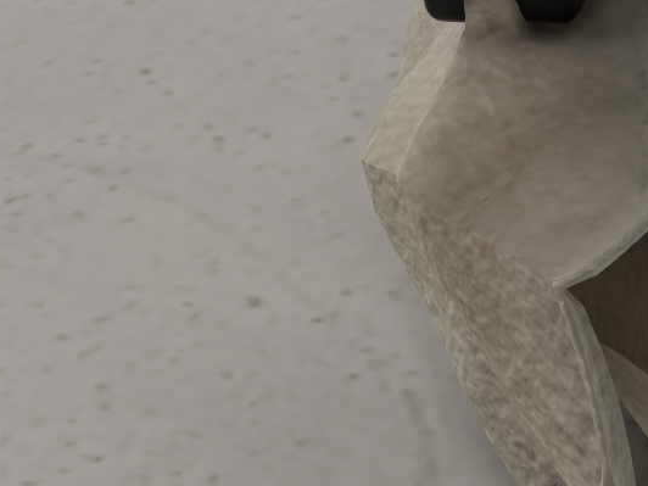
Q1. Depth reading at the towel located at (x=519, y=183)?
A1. The depth of the towel located at (x=519, y=183) is 304 millimetres.

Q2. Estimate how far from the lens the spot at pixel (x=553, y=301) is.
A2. The camera is separated from the spot at pixel (x=553, y=301) by 289 millimetres.

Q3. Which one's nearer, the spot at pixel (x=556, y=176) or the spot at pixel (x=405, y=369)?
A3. Checking the spot at pixel (x=556, y=176) against the spot at pixel (x=405, y=369), the one with less depth is the spot at pixel (x=556, y=176).

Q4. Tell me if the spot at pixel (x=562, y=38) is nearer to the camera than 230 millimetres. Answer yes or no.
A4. No

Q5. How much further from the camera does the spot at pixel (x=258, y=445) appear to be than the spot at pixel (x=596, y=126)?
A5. The depth gap between the spot at pixel (x=596, y=126) and the farther spot at pixel (x=258, y=445) is 107 millimetres.

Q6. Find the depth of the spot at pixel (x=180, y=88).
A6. The distance between the lens and the spot at pixel (x=180, y=88) is 485 millimetres.

